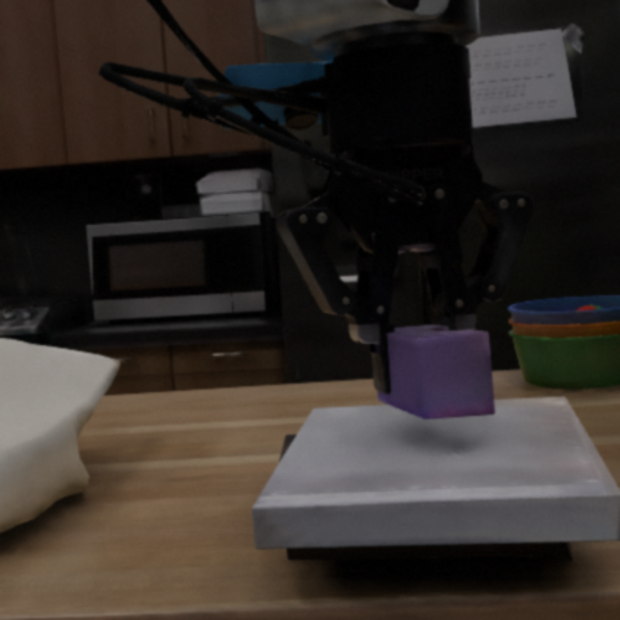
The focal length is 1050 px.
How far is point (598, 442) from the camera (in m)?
0.710
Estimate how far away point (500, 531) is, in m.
0.427
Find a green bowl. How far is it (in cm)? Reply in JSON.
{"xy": [581, 363], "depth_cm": 88.8}
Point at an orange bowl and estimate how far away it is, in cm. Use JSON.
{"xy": [606, 329], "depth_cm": 87.8}
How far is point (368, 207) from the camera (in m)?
0.537
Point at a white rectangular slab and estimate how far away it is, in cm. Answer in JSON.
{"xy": [553, 482], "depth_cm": 44.2}
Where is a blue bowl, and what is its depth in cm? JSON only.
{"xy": [545, 307], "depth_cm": 98.5}
